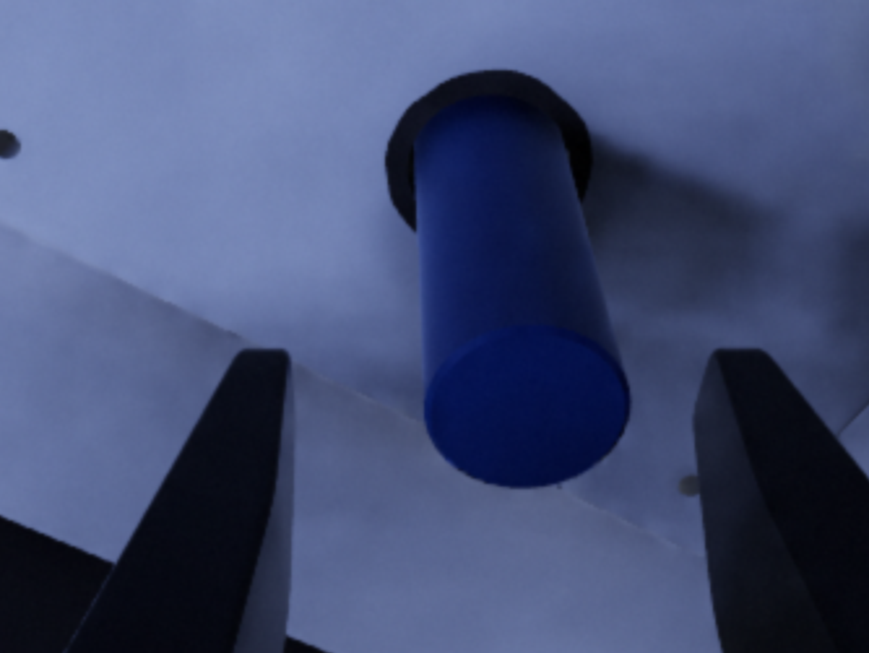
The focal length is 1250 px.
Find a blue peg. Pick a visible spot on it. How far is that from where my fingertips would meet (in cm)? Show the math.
Where the fingertips would meet: at (495, 385), depth ~ 10.3 cm
Blue peg: at (506, 225), depth ~ 10.6 cm
Forward = object depth - fingertip depth = 10.6 - 10.3 = 0.3 cm
Right of the fingertips ~ 0.1 cm
Down from the fingertips ~ -1.3 cm
Straight-line distance = sqrt(forward**2 + right**2 + down**2) = sqrt(0.3**2 + 0.1**2 + (-1.3)**2) = 1.3 cm
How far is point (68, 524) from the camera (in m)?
0.168
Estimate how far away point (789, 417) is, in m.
0.091
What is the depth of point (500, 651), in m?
0.180
